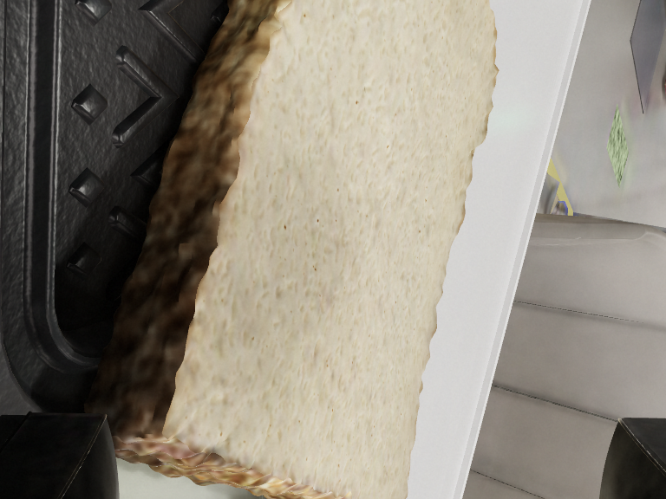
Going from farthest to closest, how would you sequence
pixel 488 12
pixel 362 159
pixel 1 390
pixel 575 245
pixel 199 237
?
1. pixel 575 245
2. pixel 488 12
3. pixel 362 159
4. pixel 199 237
5. pixel 1 390

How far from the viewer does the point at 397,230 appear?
0.212 meters

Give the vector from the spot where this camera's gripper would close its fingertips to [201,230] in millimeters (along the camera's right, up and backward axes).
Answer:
(-24, 33, -33)

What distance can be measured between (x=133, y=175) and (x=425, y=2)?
0.081 meters

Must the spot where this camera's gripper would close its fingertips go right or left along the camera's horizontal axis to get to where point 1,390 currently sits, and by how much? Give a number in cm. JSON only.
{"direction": "left", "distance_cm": 4.9}

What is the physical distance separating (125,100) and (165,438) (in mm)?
55

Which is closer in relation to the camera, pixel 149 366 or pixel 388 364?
pixel 149 366

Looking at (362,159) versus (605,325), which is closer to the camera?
(362,159)

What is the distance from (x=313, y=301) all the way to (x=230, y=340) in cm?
2.6

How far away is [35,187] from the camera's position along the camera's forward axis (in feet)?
0.442

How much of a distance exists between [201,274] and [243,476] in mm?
39

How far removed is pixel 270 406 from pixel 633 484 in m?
0.077

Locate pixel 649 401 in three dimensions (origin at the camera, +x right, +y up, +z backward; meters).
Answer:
(0.426, -0.205, -1.279)

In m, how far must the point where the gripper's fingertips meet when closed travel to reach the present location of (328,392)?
0.066

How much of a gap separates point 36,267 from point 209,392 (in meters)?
0.034

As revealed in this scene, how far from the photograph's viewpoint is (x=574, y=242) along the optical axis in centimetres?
120.7

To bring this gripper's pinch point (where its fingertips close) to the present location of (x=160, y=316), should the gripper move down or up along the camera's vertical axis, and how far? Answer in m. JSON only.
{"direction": "up", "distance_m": 0.019}

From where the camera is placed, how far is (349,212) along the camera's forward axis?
19.1cm

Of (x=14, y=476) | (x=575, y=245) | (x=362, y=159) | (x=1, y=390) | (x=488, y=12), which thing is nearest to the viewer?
(x=14, y=476)

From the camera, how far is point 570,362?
129.0cm

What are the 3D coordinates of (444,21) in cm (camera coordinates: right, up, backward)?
(2.5, 5.2, -21.6)

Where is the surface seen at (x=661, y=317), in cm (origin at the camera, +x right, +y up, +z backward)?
(43.2, -9.0, -125.3)

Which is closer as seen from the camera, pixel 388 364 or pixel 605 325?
pixel 388 364

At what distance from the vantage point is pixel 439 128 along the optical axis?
22.3cm

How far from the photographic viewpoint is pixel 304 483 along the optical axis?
18.0 cm

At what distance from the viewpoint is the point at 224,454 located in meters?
0.157

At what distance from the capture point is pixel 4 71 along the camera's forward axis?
0.404ft
